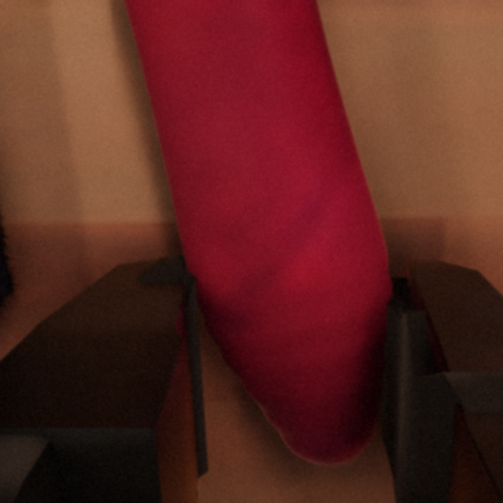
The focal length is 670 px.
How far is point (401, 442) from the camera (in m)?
0.07
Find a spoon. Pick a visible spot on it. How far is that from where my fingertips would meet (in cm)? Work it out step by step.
Where the fingertips would meet: at (296, 347), depth ≈ 9.0 cm
Spoon: at (278, 126), depth ≈ 6.8 cm
Forward = object depth − fingertip depth = 6.8 − 9.0 = -2.2 cm
Right of the fingertips ≈ -0.1 cm
Down from the fingertips ≈ -2.6 cm
Total distance = √(forward² + right² + down²) = √((-2.2)² + (-0.1)² + (-2.6)²) = 3.4 cm
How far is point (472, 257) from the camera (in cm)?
10.0
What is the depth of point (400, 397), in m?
0.07
